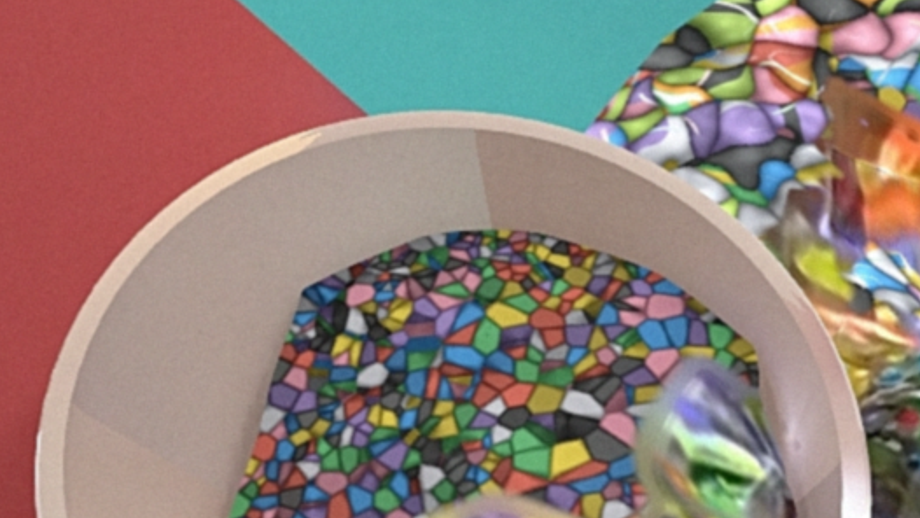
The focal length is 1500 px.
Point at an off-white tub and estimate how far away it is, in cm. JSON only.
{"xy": [196, 412], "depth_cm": 78.1}
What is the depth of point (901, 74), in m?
1.212
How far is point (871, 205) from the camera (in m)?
1.133
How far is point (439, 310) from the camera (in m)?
0.806
